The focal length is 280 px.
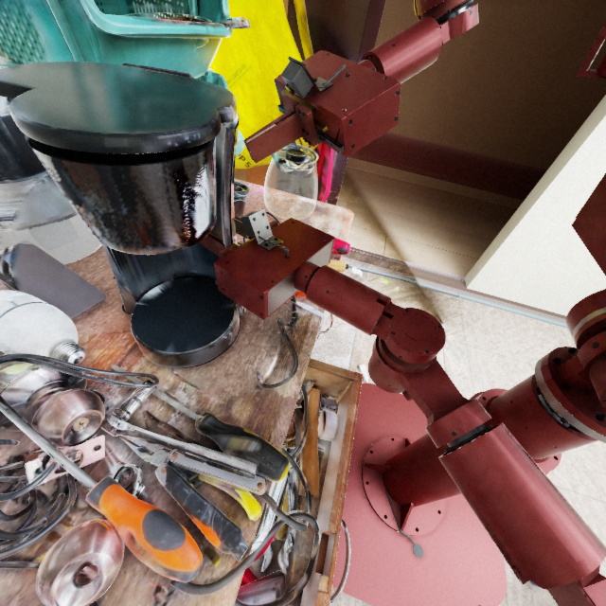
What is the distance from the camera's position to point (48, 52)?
15.64 inches

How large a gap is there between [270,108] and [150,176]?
2.520ft

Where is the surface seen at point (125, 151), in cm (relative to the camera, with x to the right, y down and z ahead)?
(-11.1, -9.4, 17.3)

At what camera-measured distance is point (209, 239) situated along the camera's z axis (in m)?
0.357

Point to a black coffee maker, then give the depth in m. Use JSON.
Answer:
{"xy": [135, 187], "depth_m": 0.190}

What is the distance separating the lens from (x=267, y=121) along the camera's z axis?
2.714ft

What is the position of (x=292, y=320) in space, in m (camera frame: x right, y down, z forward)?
(-0.018, 0.028, 0.448)

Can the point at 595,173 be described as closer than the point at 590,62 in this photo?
No

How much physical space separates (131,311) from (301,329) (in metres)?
0.253

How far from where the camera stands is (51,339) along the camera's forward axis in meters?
0.314

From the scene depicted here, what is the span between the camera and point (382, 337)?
0.292m

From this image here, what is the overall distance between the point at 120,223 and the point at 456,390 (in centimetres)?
33.6

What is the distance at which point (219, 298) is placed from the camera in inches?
15.99

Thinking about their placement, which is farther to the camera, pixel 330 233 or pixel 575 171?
pixel 575 171

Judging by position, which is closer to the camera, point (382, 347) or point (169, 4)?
point (382, 347)

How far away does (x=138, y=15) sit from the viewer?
51.5 cm

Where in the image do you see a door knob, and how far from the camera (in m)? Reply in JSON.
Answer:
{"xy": [81, 582], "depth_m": 0.210}

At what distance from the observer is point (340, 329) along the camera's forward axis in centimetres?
147.8

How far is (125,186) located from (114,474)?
26.9 cm
